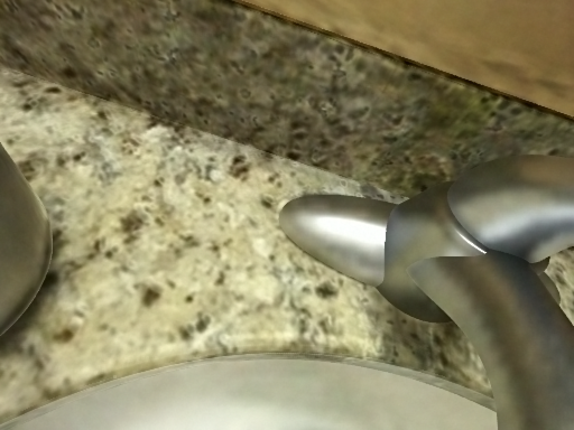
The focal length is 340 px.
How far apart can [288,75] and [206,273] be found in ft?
0.347

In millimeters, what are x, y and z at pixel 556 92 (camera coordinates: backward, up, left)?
(-147, 53, -117)

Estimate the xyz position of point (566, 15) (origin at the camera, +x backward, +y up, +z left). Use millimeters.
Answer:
(-125, 74, -103)

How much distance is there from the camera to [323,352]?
15.2 centimetres

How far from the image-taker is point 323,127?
0.190 metres

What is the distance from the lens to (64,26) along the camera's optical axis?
174 mm

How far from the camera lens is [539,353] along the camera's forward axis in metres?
0.091

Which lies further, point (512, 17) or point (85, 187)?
point (85, 187)

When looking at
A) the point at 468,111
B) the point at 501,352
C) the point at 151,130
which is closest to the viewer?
the point at 501,352

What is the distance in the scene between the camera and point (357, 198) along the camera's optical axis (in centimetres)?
18.5

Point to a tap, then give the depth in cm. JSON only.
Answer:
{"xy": [515, 203], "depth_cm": 11.1}

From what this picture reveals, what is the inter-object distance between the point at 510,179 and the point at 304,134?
0.111 meters

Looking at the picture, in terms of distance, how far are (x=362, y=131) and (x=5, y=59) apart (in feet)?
0.699

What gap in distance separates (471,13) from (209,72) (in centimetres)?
12.2

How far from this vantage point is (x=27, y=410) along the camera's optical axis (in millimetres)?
118

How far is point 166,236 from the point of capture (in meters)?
0.165

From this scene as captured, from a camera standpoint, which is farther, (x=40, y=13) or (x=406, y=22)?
(x=40, y=13)

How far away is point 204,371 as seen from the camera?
239mm
